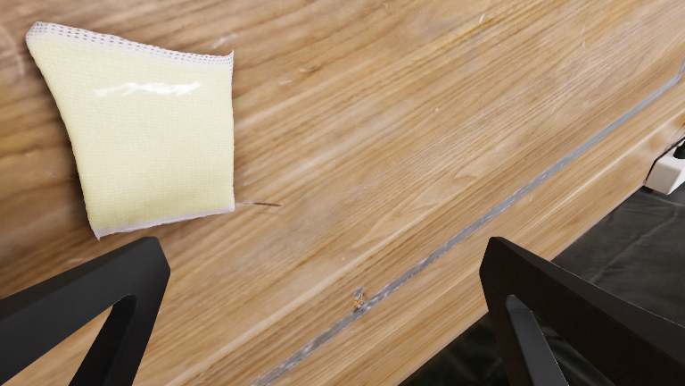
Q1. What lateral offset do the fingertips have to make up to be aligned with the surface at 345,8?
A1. right by 7 millimetres

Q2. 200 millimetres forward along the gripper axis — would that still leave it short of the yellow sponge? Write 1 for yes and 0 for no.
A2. 0

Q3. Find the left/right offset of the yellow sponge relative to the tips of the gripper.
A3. left by 87 millimetres

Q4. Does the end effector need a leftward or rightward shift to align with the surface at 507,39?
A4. right

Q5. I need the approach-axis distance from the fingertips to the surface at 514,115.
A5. 259 millimetres

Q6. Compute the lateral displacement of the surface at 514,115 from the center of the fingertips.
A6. right by 185 millimetres

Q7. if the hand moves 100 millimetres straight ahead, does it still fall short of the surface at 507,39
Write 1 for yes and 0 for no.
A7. 1

